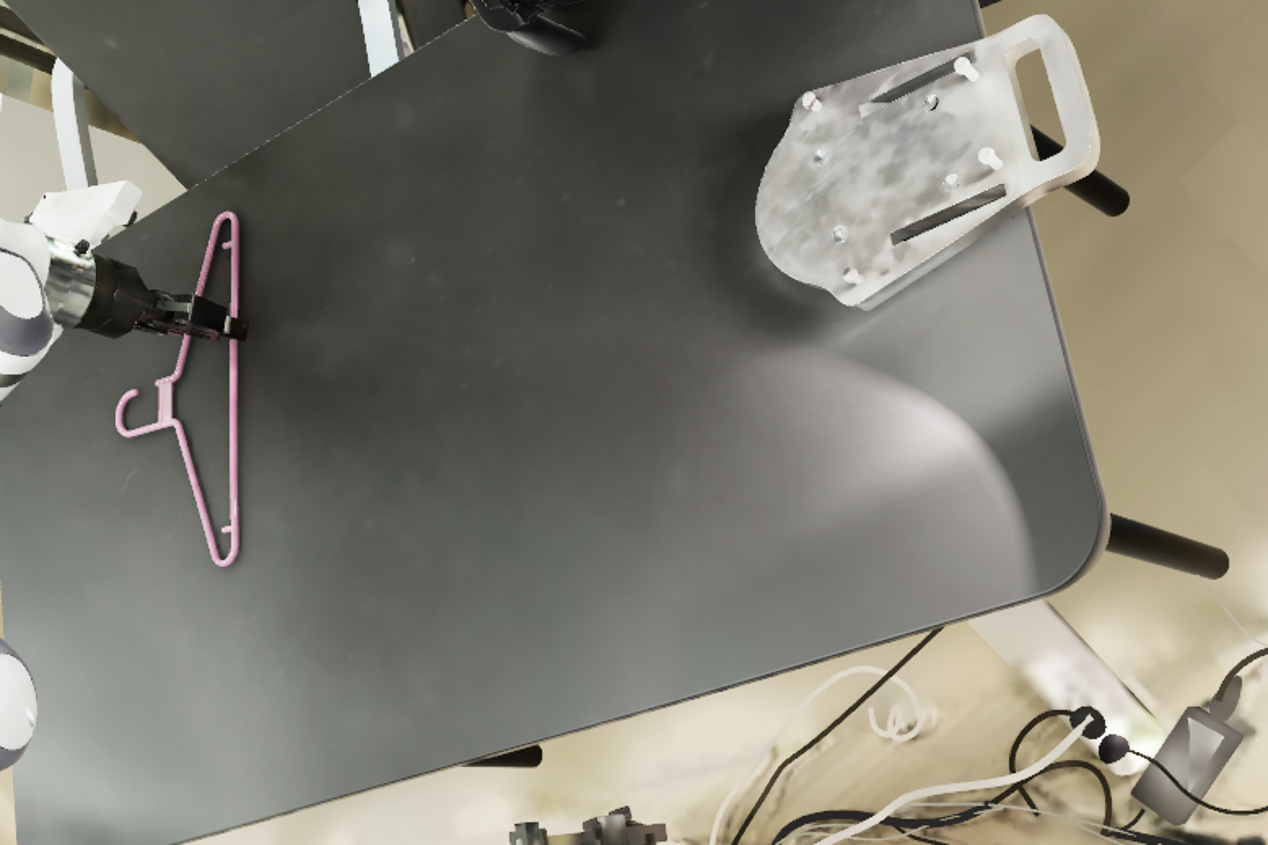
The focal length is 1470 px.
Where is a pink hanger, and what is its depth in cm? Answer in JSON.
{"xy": [166, 385], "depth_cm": 160.7}
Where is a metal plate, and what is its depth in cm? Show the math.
Location: (858, 175)
Edges: (763, 247), (1075, 54)
Size in the image = √((1075 - 763)² + (247 - 54)²) = 367 px
True size ≈ 28.6 cm
Distance = focal length · true size / size in the image = 1470 · 28.6 / 367 = 114.6 cm
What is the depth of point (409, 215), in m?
1.45
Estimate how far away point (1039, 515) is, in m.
1.07
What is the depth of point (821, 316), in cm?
118.8
